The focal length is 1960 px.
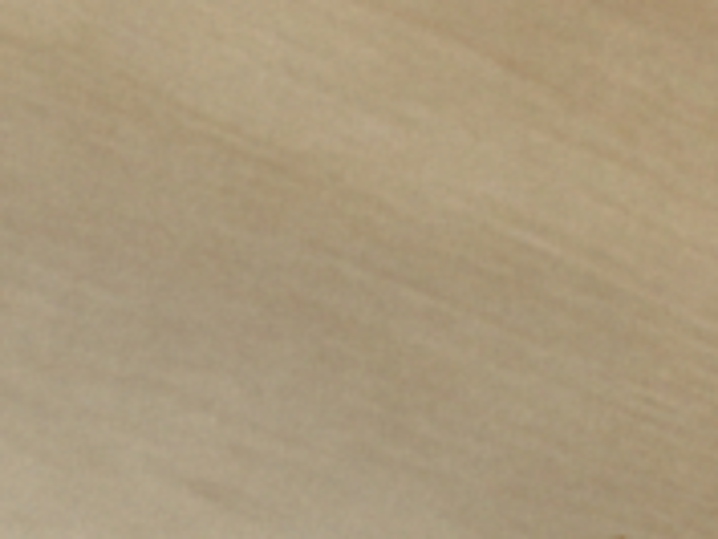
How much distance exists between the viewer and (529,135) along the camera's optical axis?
0.19 metres

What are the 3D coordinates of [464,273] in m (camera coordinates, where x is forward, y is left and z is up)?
(0.199, -0.011, 0.000)

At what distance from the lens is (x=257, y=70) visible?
0.19m

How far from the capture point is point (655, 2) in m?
0.19

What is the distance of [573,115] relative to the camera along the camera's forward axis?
7.59 inches

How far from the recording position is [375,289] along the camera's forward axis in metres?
0.20

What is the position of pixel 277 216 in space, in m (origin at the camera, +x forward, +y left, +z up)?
(0.198, 0.008, 0.005)

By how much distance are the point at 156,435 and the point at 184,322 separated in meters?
0.01

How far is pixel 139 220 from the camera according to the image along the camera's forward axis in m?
0.20

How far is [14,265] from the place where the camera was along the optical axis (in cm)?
20.1

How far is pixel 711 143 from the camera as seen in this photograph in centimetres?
19.3

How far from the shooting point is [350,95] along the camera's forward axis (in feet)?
0.63

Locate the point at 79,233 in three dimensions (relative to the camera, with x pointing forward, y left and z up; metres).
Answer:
(0.200, 0.028, 0.004)
